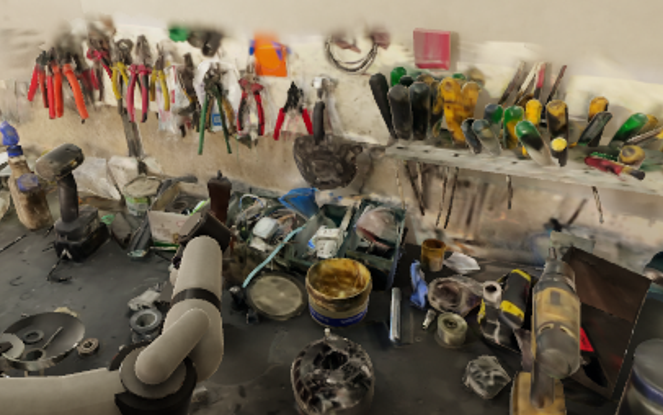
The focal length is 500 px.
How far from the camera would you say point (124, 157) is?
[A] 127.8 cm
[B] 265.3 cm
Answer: [A] 127.8 cm
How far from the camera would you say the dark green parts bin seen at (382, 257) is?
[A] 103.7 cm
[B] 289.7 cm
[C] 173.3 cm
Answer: [A] 103.7 cm
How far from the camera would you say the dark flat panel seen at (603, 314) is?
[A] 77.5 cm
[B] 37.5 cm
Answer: [A] 77.5 cm
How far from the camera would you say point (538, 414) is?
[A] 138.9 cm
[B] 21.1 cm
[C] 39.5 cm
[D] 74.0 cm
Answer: [D] 74.0 cm
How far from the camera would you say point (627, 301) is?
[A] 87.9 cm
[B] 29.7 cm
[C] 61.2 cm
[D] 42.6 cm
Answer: [A] 87.9 cm
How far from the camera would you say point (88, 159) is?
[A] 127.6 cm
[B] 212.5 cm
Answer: [A] 127.6 cm
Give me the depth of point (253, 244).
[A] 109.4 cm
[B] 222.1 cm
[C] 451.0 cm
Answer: [A] 109.4 cm
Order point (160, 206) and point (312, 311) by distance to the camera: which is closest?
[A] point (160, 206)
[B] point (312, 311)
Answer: [B] point (312, 311)
